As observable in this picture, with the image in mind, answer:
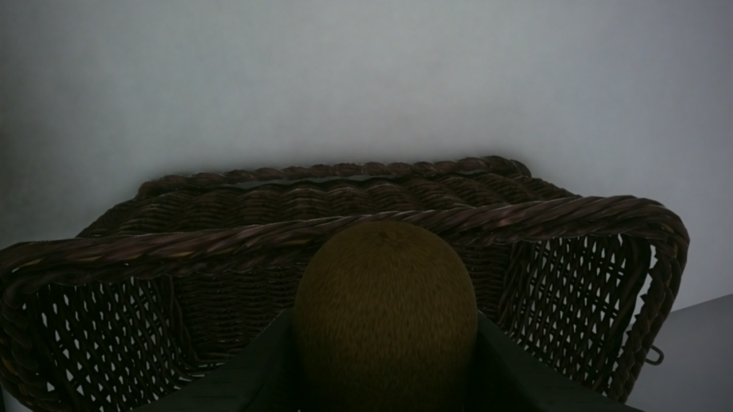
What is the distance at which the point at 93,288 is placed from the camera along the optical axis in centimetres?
23.0

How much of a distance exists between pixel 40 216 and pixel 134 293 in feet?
0.235

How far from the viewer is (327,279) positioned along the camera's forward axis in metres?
0.116

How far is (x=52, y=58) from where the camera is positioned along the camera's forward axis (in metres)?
0.226

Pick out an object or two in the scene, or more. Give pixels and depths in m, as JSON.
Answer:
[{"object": "brown kiwi", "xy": [367, 312], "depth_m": 0.109}, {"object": "dark brown wicker basket", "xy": [479, 199], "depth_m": 0.220}]

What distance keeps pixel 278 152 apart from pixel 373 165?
5.5cm

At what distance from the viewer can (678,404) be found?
0.320 meters

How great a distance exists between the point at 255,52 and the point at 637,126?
23.2cm

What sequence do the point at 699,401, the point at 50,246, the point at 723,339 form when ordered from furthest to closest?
the point at 723,339, the point at 699,401, the point at 50,246

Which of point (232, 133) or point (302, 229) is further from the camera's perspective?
point (232, 133)

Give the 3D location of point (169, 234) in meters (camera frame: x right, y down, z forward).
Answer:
(-0.073, 0.010, 0.171)

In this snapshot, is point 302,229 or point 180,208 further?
point 180,208

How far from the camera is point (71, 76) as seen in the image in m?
0.231

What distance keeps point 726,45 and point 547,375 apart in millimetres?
266

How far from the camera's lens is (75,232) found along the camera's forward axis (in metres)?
0.276

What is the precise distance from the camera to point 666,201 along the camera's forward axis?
32.0 cm

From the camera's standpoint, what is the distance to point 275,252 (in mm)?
177

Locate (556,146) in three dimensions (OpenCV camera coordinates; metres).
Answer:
(0.118, -0.037, 0.287)
